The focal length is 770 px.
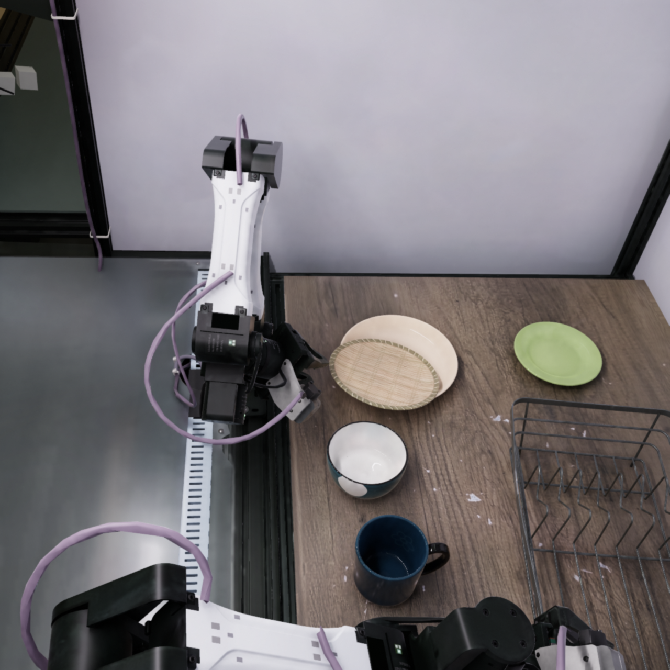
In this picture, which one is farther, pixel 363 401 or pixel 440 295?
pixel 440 295

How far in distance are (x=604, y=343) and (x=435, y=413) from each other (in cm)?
37.3

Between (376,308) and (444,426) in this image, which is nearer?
(444,426)

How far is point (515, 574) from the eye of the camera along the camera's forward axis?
1046mm

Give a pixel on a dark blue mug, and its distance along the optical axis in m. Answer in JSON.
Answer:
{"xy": [380, 570], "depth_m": 1.028}

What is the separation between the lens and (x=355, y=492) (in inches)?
42.19

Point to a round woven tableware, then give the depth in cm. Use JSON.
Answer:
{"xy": [386, 363], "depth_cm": 127.9}

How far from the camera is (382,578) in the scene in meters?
0.935

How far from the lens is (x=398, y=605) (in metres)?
1.001

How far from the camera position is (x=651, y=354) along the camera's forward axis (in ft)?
4.511

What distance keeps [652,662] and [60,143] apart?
4.906 ft

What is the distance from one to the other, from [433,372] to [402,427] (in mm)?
118

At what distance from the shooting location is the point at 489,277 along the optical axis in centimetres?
151.3

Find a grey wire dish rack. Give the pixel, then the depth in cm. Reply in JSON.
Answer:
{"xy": [525, 534], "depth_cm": 96.4}

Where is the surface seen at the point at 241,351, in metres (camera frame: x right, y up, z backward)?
(-0.117, -0.021, -0.962)

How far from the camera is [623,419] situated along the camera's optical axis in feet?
4.135

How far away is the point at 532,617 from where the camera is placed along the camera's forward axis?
100.4cm

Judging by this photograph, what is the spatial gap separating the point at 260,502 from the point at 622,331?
29.41 inches

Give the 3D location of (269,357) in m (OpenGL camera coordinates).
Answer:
(-0.092, -0.031, -1.075)

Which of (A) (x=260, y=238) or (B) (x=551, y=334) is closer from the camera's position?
(A) (x=260, y=238)
